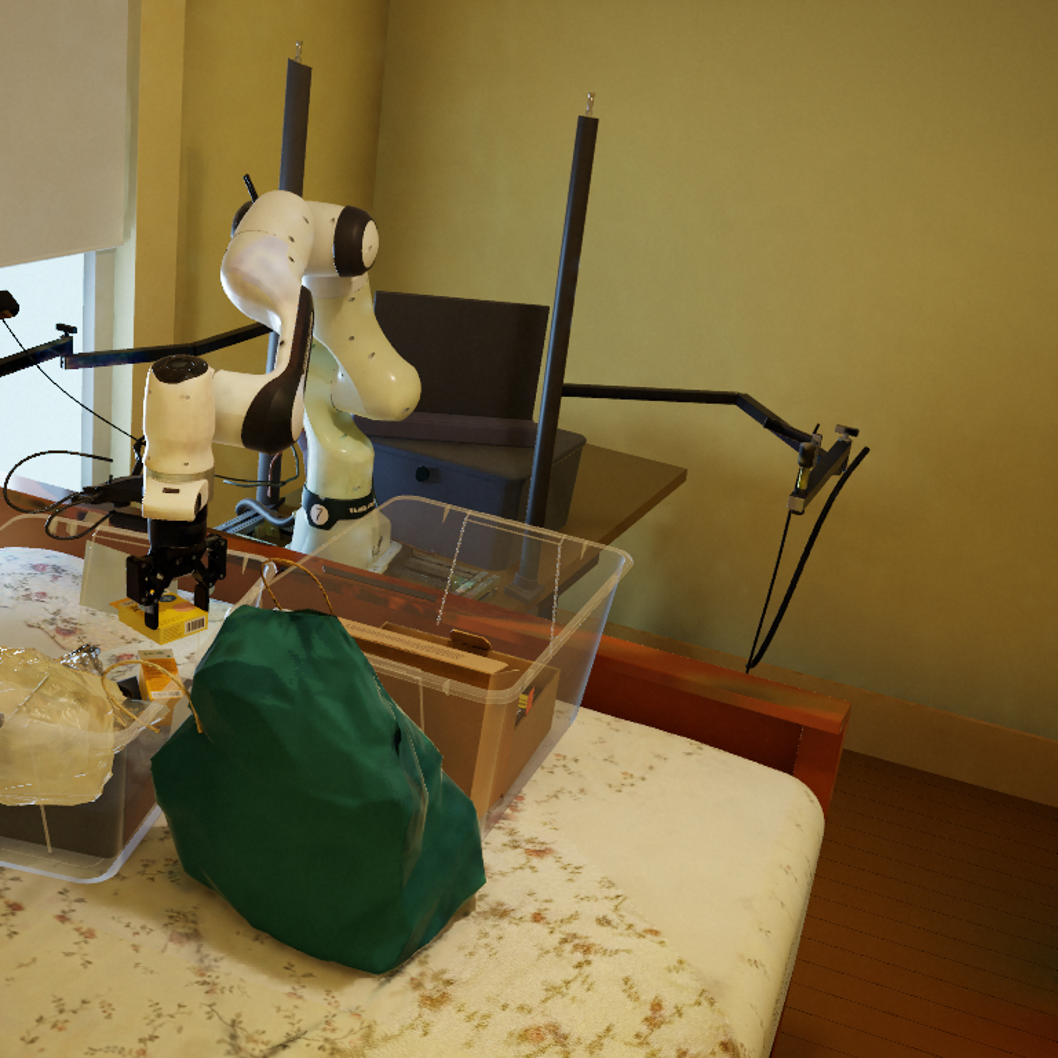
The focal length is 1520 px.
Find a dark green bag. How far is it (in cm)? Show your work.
Location: (247, 781)
Edges: (202, 657), (413, 954)
Span in pixels = sqrt((413 - 202)^2 + (954 - 657)^2) = 364 px
Real span ≈ 40.2 cm
Distance = focal length * real span / span in pixels = 1520 * 40.2 / 364 = 167.9 cm
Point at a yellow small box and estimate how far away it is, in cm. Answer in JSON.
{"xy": [178, 610], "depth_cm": 201.0}
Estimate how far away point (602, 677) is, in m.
2.377
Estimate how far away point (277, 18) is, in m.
3.355
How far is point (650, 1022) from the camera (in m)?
1.636
